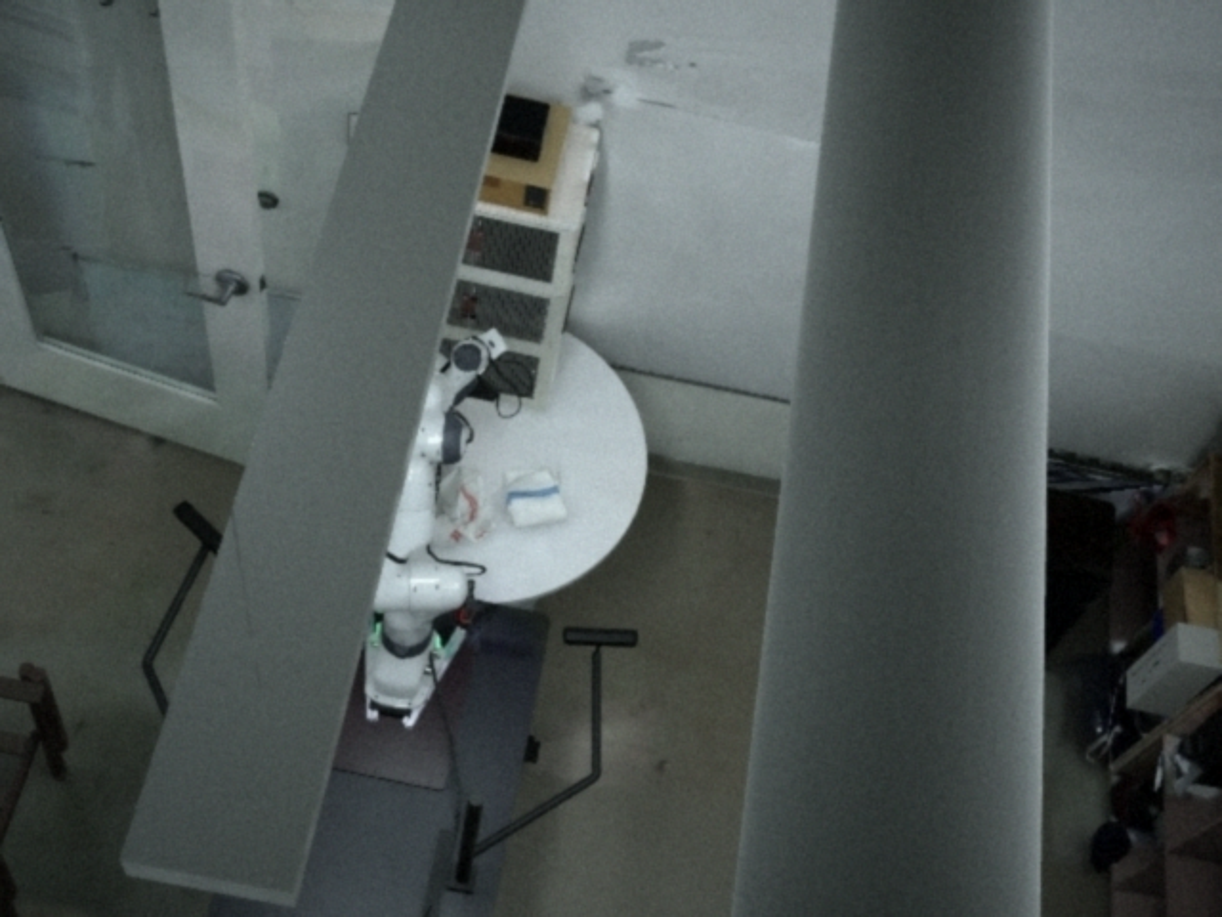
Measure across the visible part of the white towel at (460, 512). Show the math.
Physical size ≈ 17.5 cm
Opposite edges: (453, 470), (465, 536)
Size in pixels = √((465 − 453)² + (536 − 470)²) = 67 px
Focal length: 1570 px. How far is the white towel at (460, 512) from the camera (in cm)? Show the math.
Distance = focal length × physical size ÷ size in pixels = 1570 × 17.5 ÷ 67 = 410.1 cm
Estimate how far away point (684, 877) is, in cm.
445.5
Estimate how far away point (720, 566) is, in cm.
496.4
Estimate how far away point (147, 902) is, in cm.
422.6
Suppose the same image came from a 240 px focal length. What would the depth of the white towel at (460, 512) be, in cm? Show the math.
Distance = focal length × physical size ÷ size in pixels = 240 × 17.5 ÷ 67 = 62.7 cm
